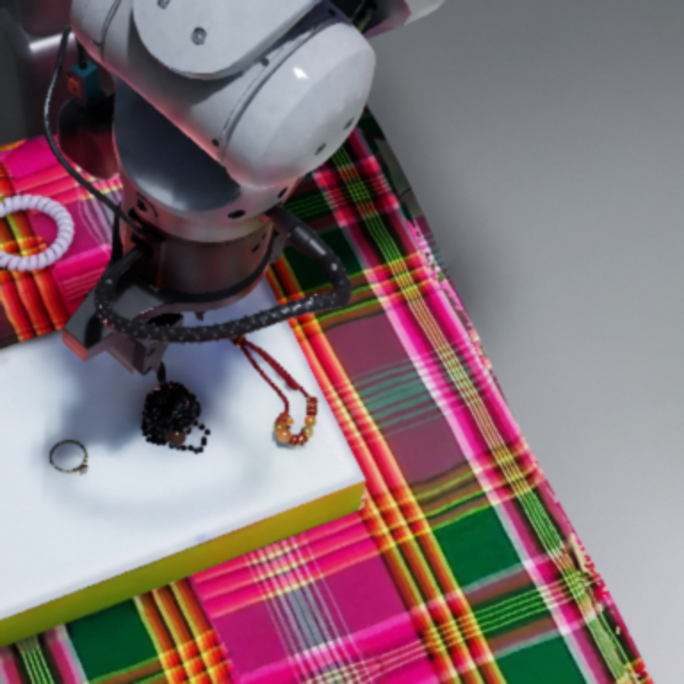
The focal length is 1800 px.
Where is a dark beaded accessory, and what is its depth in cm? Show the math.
Pixel: (171, 399)
Opposite edges: (169, 448), (185, 384)
Apparent size = √((185 − 169)² + (448 − 384)²) = 66 px
Physical size ≈ 3.5 cm
Depth = focal length × physical size ÷ apparent size = 1800 × 3.5 ÷ 66 = 95.5 cm
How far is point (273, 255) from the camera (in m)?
0.884
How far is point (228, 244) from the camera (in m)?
0.776
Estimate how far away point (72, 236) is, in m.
1.065
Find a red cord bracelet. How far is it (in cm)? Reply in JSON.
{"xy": [285, 417], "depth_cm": 97.0}
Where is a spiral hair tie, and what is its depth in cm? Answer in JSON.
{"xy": [52, 252], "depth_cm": 105.2}
